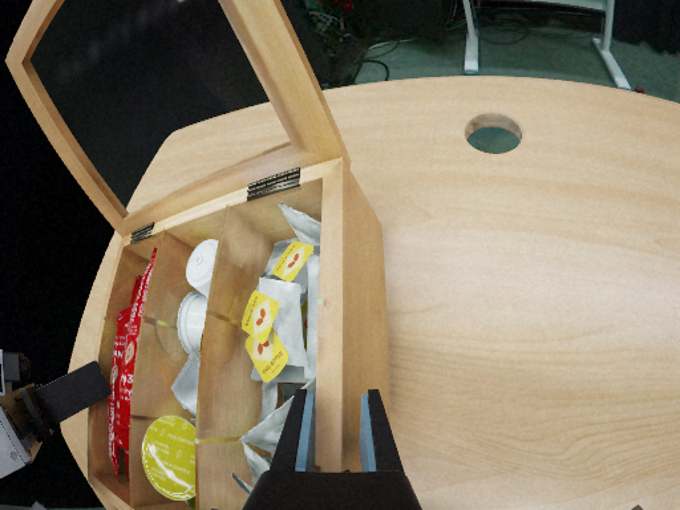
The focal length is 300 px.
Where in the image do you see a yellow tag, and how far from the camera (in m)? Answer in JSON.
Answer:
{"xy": [267, 356], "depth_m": 0.157}

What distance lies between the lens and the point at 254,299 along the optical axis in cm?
17.3

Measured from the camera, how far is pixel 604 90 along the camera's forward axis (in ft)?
0.611

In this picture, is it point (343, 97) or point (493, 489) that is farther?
point (343, 97)

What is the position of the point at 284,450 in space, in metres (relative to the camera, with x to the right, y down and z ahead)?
(-0.016, 0.058, 0.076)

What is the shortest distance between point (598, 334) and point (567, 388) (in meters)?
0.038

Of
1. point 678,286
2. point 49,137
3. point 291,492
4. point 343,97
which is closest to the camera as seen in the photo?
point 291,492

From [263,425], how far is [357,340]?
0.224 ft

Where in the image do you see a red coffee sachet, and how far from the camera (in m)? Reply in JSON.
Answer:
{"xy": [112, 407], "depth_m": 0.173}

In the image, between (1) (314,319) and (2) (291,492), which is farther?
(1) (314,319)

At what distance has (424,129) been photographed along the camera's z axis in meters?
0.248

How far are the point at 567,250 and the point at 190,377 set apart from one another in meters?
0.263

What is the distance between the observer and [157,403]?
168 millimetres

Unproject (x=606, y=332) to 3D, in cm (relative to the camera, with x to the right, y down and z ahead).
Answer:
(16.1, 4.7, 13.0)

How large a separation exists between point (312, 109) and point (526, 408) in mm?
202

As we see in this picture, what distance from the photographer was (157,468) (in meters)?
0.125

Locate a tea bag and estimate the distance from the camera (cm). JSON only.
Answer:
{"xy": [287, 326], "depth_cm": 15.7}

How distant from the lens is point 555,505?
10.0 centimetres

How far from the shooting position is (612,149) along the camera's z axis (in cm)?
16.7

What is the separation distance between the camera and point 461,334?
17.0 cm
